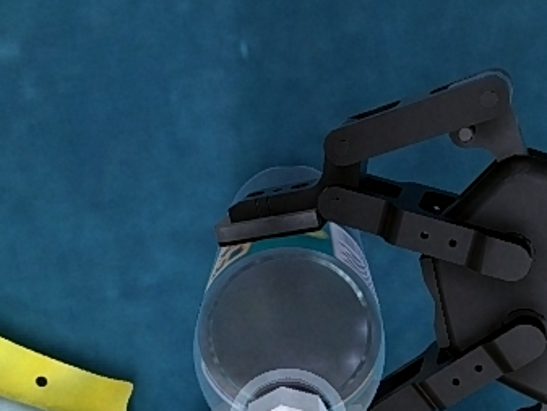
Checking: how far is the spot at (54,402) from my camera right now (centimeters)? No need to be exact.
That's 47 cm.

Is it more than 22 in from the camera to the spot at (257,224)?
nope

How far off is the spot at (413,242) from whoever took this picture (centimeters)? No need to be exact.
30 cm from the camera.

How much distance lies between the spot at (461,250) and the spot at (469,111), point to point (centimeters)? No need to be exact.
Best guess: 4 cm.

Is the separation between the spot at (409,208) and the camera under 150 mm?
nope

